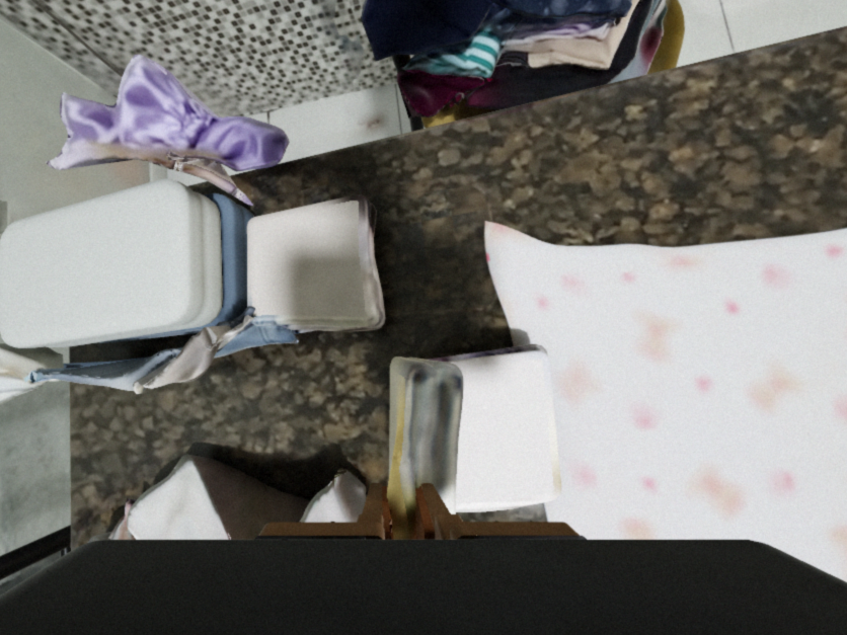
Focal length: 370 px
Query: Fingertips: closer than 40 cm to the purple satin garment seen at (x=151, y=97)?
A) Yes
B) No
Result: A) Yes
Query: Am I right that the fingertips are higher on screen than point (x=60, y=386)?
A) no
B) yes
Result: A) no
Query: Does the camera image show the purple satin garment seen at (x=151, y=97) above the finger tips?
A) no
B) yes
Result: B) yes
